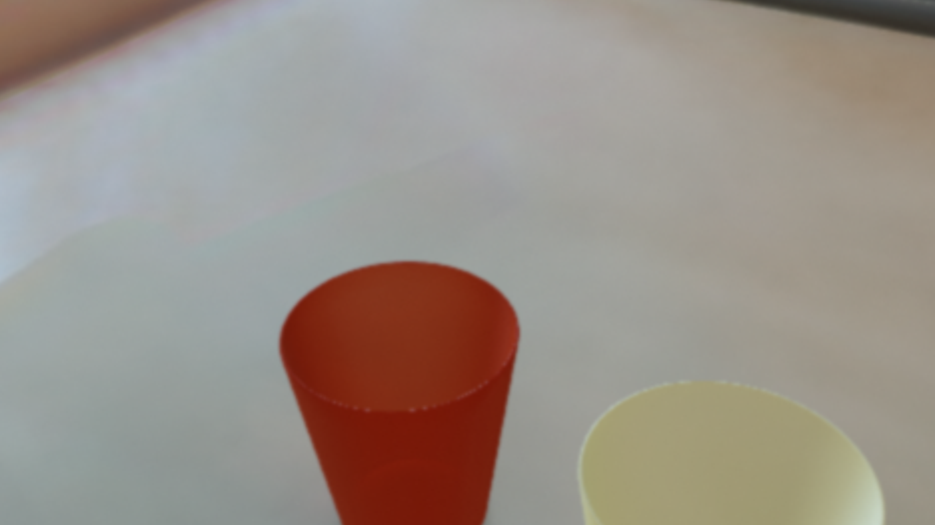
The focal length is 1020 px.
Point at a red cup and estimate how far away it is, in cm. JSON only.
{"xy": [394, 332], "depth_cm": 36.9}
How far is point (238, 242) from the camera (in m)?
0.523
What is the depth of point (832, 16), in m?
0.726
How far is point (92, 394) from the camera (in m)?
0.433
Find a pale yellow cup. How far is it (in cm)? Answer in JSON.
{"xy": [736, 472], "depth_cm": 30.9}
